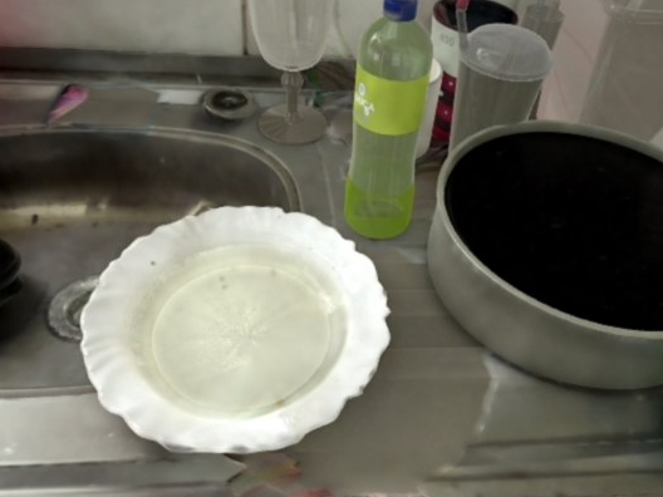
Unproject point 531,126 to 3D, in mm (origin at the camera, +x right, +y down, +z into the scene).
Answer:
(195, -119, 549)

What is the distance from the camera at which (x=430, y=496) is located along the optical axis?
360mm

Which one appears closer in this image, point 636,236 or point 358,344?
point 358,344

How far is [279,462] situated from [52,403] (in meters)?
0.17

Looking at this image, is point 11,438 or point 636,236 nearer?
point 11,438

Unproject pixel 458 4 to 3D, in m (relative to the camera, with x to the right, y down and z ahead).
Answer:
(0.111, -0.212, 0.491)

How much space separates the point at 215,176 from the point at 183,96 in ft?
0.36

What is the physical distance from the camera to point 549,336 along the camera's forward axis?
15.75 inches

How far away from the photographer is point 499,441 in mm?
398

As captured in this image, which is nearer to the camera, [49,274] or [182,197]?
[49,274]

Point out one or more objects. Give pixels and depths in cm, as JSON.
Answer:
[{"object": "clear cup", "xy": [480, 112], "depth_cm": 53.6}, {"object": "white plate", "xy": [235, 314], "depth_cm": 45.5}, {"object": "green detergent bottle", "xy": [382, 42], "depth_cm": 41.5}, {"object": "clear wine glass", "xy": [293, 13], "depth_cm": 53.0}]

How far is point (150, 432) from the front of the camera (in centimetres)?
35.3

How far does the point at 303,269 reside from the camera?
1.604 feet

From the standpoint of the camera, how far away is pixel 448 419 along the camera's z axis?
1.337 ft

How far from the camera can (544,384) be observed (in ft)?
1.42

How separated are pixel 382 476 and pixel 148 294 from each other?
8.96 inches

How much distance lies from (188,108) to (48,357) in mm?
316

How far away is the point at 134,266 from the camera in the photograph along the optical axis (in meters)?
0.46
